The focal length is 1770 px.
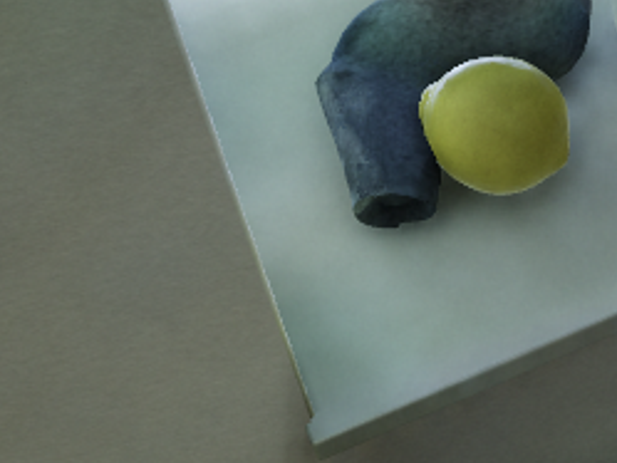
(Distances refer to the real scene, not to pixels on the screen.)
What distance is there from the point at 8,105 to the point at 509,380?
34.0 cm

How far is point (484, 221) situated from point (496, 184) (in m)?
0.031

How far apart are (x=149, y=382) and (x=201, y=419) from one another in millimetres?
44

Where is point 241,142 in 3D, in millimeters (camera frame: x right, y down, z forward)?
(-36, -48, 950)

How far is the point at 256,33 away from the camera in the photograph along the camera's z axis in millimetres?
998

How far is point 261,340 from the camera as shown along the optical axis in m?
0.776

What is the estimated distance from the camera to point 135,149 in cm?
66.4

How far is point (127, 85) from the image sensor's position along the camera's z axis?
2.095 ft

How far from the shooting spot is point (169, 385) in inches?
30.55

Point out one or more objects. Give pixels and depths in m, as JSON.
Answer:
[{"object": "yellow lemon", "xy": [501, 105], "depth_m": 0.846}]

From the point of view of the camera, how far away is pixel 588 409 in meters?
0.919

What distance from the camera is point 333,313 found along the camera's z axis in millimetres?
871

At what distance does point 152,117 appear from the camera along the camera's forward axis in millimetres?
655

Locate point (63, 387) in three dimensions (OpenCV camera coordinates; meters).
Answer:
(-0.103, 0.065, 0.751)
